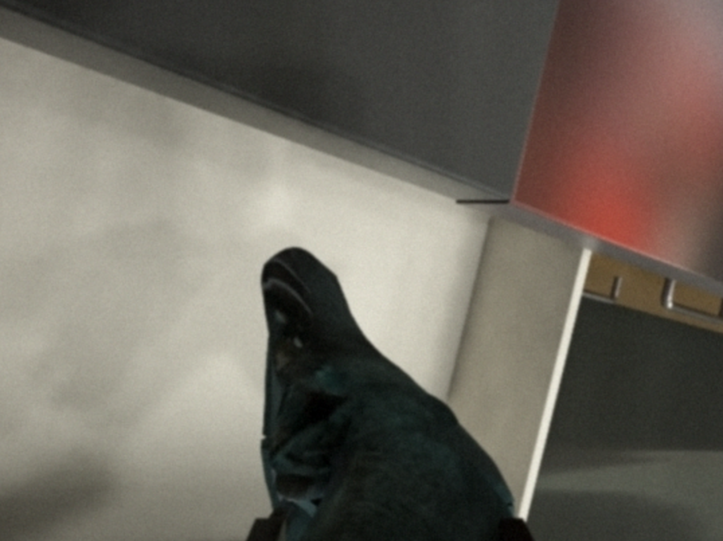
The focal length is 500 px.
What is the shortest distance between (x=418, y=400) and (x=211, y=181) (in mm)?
227

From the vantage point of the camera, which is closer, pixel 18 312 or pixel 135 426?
pixel 18 312

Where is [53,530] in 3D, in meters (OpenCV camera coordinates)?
(-0.185, 0.156, 0.301)

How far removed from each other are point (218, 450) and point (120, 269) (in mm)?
139

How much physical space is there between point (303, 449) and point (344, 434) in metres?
0.012

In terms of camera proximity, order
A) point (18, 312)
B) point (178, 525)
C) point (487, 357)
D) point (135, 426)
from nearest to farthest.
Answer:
point (18, 312) < point (135, 426) < point (178, 525) < point (487, 357)

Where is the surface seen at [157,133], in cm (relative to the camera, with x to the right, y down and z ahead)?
(-12.2, -8.2, 30.3)

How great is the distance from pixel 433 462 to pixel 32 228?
0.264m

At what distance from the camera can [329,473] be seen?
0.133m

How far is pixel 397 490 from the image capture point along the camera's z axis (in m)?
0.107

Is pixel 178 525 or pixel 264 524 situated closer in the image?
pixel 264 524

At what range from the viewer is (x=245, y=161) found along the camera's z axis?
1.082 ft

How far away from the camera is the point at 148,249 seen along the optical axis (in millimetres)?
308

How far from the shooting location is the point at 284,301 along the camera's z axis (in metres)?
0.209

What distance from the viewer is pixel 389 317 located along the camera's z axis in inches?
15.69

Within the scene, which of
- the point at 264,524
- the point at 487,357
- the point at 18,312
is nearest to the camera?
the point at 264,524

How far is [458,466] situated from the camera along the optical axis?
12.2 centimetres

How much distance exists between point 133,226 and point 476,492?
25.8 cm

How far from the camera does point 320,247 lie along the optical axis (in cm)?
36.3

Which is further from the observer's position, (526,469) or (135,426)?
(526,469)

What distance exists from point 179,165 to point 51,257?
0.088 metres

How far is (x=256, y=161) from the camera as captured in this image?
33.3 centimetres

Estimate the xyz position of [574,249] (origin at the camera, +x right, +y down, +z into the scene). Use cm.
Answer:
(15.2, -1.5, 35.5)
